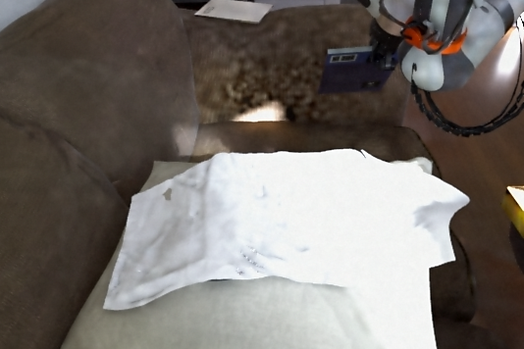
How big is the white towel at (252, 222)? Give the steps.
Real span ≈ 40.2 cm
Opposite edges: (123, 236), (469, 200)
Apparent span = √((469 - 123)² + (236 - 200)²) = 348 px
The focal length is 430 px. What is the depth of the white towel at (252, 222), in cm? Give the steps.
Depth = focal length × real span / apparent span = 430 × 40.2 / 348 = 49.7 cm
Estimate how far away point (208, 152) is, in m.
1.11
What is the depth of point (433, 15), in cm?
51.8
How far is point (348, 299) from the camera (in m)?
0.41
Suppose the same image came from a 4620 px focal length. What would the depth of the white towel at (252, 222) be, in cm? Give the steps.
Depth = focal length × real span / apparent span = 4620 × 40.2 / 348 = 533.7 cm
